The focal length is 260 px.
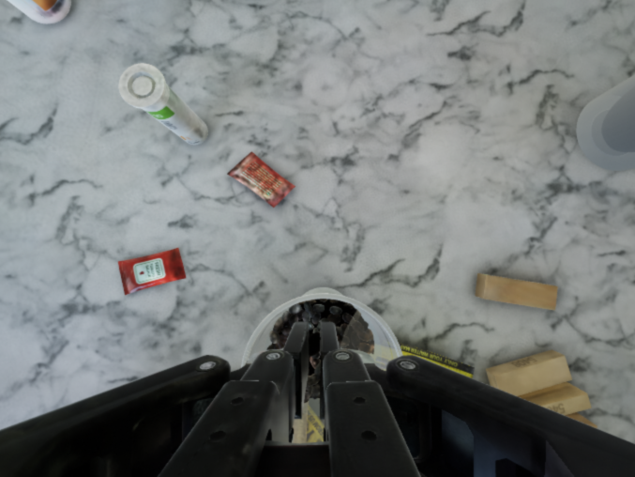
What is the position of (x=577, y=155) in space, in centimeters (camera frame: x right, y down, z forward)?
(28.9, -9.3, 27.9)

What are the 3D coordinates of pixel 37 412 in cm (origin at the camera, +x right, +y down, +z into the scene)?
(-28.4, 17.6, 28.4)

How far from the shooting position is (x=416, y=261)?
11.03 inches

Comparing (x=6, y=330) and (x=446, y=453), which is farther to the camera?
(x=6, y=330)

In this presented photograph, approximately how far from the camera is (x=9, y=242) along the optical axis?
286 mm

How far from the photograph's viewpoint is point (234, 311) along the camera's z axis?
282mm

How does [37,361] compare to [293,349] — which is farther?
[37,361]

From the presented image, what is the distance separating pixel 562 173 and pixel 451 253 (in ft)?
0.504

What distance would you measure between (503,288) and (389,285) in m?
0.113

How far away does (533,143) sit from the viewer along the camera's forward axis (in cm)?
28.0

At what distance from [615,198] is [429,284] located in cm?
22.9

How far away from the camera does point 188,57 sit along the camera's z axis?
28.6 centimetres

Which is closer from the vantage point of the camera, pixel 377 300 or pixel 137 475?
pixel 137 475

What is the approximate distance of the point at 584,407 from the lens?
0.825 feet

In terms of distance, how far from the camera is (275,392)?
0.058 metres

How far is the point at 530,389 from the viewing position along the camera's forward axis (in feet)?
0.861

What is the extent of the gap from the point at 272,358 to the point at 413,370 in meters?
0.040

